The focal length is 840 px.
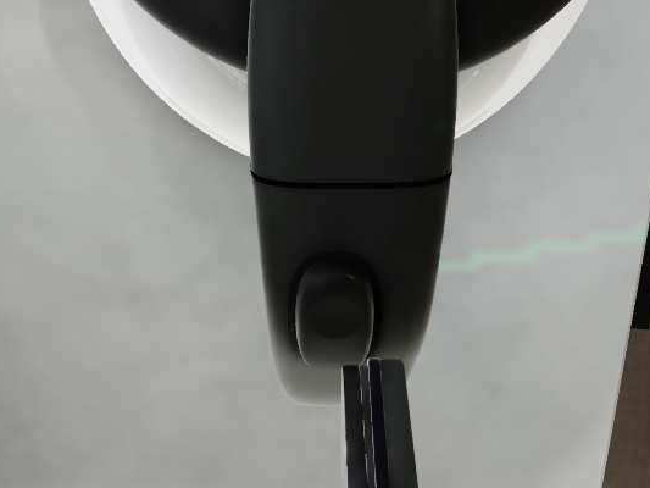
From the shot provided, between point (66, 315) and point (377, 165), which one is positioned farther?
point (66, 315)

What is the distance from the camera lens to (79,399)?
1.124ft

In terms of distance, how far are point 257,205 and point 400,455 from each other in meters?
0.054

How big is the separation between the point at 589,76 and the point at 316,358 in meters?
0.213

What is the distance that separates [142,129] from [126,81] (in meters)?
0.020

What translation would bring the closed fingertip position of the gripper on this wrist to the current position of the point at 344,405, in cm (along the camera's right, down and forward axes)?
(-0.5, -0.3, -1.4)

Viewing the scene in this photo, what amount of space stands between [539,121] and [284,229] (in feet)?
0.686

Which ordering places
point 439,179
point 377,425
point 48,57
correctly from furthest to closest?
point 48,57, point 439,179, point 377,425

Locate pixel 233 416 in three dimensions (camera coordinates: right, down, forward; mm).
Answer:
(-37, 71, 344)

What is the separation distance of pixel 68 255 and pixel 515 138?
0.603ft

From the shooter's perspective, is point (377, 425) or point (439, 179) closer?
point (377, 425)

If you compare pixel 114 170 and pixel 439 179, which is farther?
pixel 114 170

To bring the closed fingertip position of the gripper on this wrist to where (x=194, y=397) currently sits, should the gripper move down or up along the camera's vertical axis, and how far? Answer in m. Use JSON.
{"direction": "down", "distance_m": 0.035}

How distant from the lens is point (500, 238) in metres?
0.337

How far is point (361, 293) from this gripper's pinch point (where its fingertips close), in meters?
0.020

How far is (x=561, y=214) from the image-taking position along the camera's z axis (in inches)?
13.21

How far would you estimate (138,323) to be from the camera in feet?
1.113

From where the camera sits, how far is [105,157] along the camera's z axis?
1.087 feet

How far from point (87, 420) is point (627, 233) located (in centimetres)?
23.2

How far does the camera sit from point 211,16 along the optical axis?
0.144m

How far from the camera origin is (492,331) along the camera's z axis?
0.341m

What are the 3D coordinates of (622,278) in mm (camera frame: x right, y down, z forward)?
(120, 14, 339)

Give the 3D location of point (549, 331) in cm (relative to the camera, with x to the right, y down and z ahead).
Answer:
(9.1, 3.5, 34.1)

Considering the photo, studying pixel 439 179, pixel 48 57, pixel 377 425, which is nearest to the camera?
pixel 377 425

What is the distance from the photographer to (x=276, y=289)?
15.8cm

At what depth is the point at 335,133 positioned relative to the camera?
5.54 inches

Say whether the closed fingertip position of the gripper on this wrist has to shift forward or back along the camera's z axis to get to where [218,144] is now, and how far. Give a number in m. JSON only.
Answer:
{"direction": "forward", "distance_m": 0.187}
